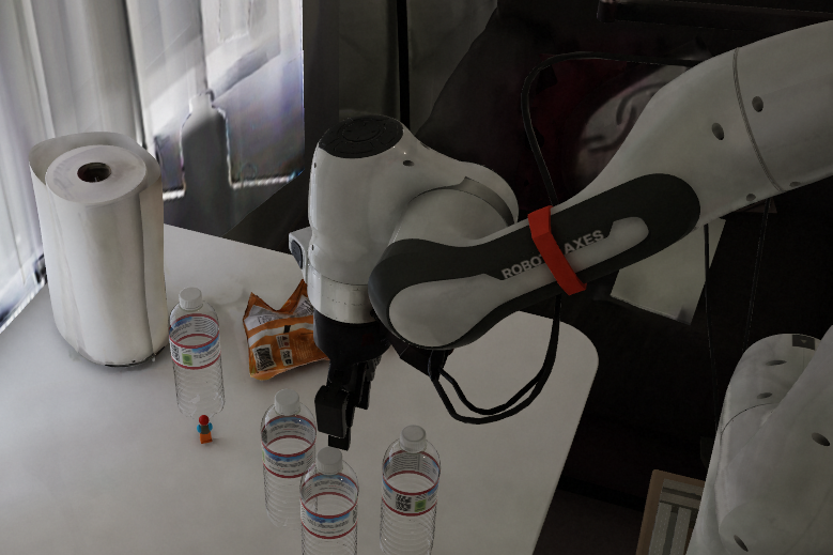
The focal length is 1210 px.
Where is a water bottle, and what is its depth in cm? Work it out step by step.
Location: (412, 518)
Edge pixels: (381, 501), (437, 504)
Size in the image = sqrt((437 - 381)^2 + (504 - 501)^2) = 56 px
Actual size: about 6.1 cm
Depth = focal length * actual size / size in the image = 1210 * 6.1 / 56 = 131.8 cm
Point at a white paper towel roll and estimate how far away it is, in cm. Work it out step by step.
Location: (117, 218)
Edge pixels: (89, 132), (126, 364)
Size in the image = sqrt((126 - 89)^2 + (364 - 132)^2) = 235 px
Actual size: about 31.3 cm
Depth = focal length * actual size / size in the image = 1210 * 31.3 / 235 = 161.2 cm
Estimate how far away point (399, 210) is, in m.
1.014
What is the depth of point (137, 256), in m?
1.548
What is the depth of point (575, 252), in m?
0.886
